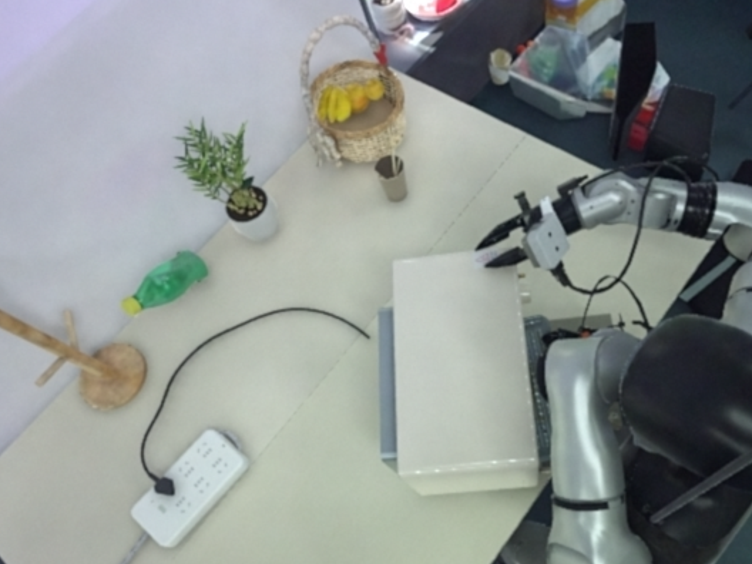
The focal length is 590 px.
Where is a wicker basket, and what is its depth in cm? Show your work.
Location: (359, 138)
Opposite edges: (340, 14), (363, 162)
Size in the image = sqrt((363 - 340)**2 + (162 - 14)**2) = 150 px
Physical size ~ 24.7 cm
Depth = focal length * physical size / size in the image = 590 * 24.7 / 150 = 97.2 cm
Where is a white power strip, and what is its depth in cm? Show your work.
Location: (201, 477)
Opposite edges: (172, 466), (212, 505)
Size in the image = sqrt((212 - 172)**2 + (505 - 466)**2) = 56 px
Physical size ~ 9.1 cm
Depth = focal length * physical size / size in the image = 590 * 9.1 / 56 = 95.9 cm
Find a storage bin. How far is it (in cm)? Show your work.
Location: (554, 74)
Opposite edges: (492, 80), (588, 69)
Size in the image = sqrt((588 - 492)**2 + (80 - 69)**2) = 97 px
Physical size ~ 32.0 cm
Depth = focal length * physical size / size in the image = 590 * 32.0 / 97 = 194.6 cm
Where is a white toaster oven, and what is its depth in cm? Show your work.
Location: (473, 400)
Opposite edges: (441, 255), (469, 491)
Size in the image = sqrt((469 - 441)**2 + (491 - 255)**2) = 238 px
Physical size ~ 32.4 cm
Depth = focal length * physical size / size in the image = 590 * 32.4 / 238 = 80.3 cm
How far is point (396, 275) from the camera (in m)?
0.819
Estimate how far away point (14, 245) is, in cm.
83.5
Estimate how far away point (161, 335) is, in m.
1.049
